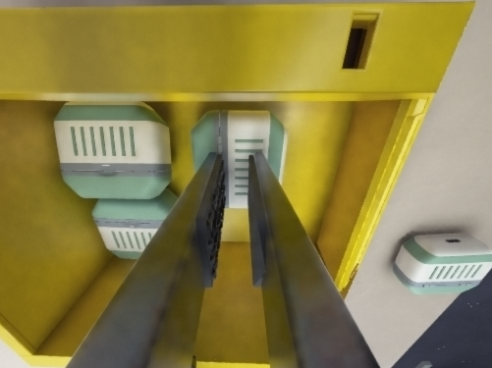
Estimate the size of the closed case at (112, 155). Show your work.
Actual span ≈ 4.1 cm
Edge pixels: (112, 101), (112, 197)
Apparent span = 197 - 101 = 96 px
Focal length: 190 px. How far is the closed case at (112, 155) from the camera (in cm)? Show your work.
Distance from the camera = focal length * actual span / apparent span = 190 * 4.1 / 96 = 8.1 cm
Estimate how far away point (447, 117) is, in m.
0.10
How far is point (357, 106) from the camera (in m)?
0.09
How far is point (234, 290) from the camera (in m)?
0.10
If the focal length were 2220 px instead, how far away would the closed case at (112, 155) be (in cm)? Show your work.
Distance from the camera = focal length * actual span / apparent span = 2220 * 4.1 / 96 = 94.8 cm
